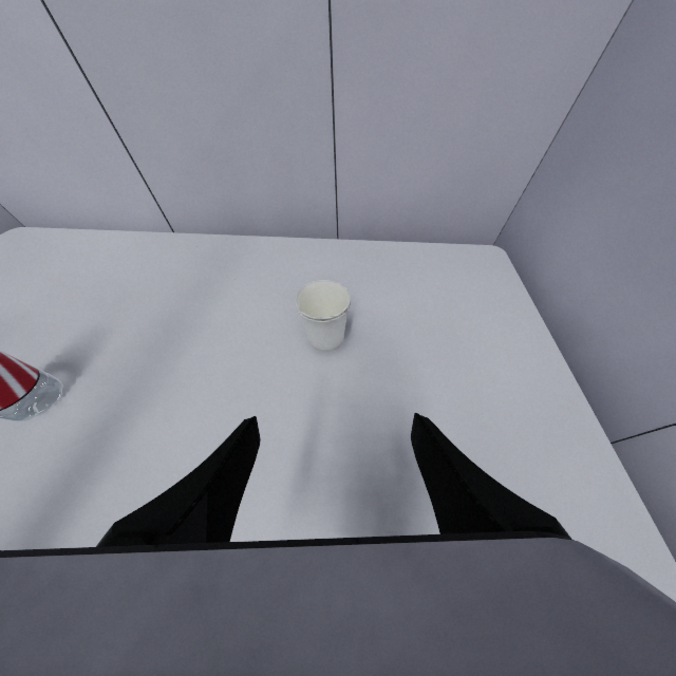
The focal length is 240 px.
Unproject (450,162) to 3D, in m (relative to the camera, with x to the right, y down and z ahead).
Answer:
(0.216, -0.338, 0.462)

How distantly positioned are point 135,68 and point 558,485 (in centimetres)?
82.6

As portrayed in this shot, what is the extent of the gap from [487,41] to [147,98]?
0.547m

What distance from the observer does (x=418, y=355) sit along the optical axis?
361 millimetres

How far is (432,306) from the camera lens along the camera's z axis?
421 millimetres

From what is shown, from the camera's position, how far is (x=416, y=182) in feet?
1.626

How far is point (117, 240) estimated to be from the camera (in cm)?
56.9

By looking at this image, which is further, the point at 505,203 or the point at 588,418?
the point at 505,203

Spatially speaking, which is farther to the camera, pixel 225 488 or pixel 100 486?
pixel 100 486

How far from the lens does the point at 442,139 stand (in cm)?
43.7

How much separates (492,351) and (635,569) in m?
0.242

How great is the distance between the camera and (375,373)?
34.4 cm

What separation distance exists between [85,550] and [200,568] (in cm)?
1.2

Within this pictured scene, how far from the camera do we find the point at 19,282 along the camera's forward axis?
1.576 feet

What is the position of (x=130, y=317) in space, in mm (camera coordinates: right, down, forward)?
(-360, -36, 418)

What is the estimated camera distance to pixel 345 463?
275 mm

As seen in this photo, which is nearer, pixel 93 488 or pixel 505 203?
pixel 93 488
